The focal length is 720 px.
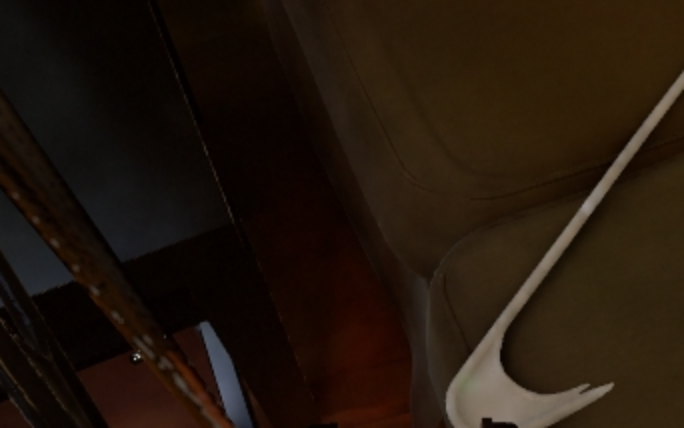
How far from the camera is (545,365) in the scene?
14.62 inches

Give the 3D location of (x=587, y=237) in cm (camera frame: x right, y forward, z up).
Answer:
(14.3, 40.9, -1.3)

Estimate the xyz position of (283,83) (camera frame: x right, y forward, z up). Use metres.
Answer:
(-0.090, 1.122, 0.203)

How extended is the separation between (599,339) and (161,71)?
34.7 cm

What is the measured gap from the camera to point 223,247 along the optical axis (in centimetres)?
45.9

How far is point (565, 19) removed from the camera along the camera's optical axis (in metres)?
0.485

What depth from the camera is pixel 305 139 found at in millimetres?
1056

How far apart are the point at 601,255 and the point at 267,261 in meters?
0.602

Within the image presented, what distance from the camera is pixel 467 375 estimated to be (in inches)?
14.56

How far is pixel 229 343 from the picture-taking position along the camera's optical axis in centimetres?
57.4

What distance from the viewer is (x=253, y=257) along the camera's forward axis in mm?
491

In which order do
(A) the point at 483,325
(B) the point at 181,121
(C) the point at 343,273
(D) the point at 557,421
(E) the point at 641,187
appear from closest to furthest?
1. (D) the point at 557,421
2. (A) the point at 483,325
3. (E) the point at 641,187
4. (B) the point at 181,121
5. (C) the point at 343,273

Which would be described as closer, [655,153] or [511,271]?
[511,271]

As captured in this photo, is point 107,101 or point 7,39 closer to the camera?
point 107,101

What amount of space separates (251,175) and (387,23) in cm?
55.5

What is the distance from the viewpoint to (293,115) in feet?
3.557

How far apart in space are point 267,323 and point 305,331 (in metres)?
0.322

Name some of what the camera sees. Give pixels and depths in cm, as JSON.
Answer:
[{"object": "black hanger", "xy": [43, 401], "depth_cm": 14.7}, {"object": "white hanger", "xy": [487, 391], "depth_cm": 36.6}]
